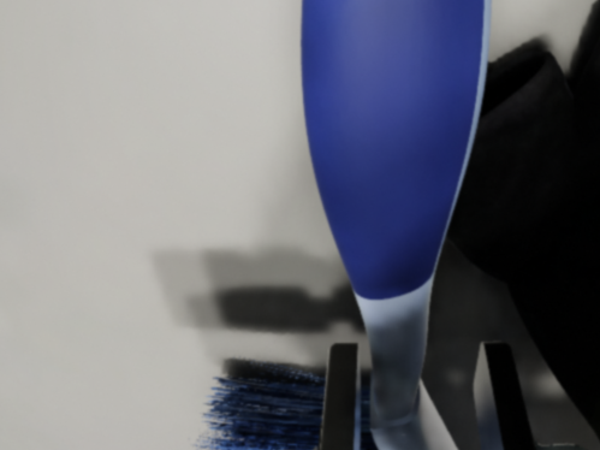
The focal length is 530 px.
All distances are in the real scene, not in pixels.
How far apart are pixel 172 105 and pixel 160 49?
0.01 meters

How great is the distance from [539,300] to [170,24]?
94 mm

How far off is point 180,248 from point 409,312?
0.196ft

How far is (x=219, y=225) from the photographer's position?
0.13 meters

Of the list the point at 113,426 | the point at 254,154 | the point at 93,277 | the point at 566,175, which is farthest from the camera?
the point at 113,426

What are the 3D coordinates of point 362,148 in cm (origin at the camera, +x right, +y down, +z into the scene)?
(0.9, -1.1, 7.8)

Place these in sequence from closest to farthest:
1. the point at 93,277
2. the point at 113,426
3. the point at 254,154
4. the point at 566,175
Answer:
1. the point at 566,175
2. the point at 254,154
3. the point at 93,277
4. the point at 113,426

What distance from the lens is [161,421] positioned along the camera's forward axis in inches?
7.31

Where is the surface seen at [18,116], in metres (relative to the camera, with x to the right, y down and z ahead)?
(-0.068, -0.023, 0.114)

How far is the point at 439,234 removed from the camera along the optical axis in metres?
0.09

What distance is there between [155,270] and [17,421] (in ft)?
0.46

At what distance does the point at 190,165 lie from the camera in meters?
0.12

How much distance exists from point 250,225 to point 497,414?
68 mm

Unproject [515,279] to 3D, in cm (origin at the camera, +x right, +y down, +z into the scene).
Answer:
(4.5, 1.2, 10.7)

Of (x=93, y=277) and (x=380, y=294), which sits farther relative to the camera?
(x=93, y=277)

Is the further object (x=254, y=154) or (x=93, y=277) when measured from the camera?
(x=93, y=277)

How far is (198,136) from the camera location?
4.39 inches

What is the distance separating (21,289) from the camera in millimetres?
151

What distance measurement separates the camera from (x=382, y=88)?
0.07m

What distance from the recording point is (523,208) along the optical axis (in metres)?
0.10

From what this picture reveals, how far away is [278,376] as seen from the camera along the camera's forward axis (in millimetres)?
159

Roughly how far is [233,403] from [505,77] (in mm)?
113

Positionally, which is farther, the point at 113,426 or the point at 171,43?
the point at 113,426
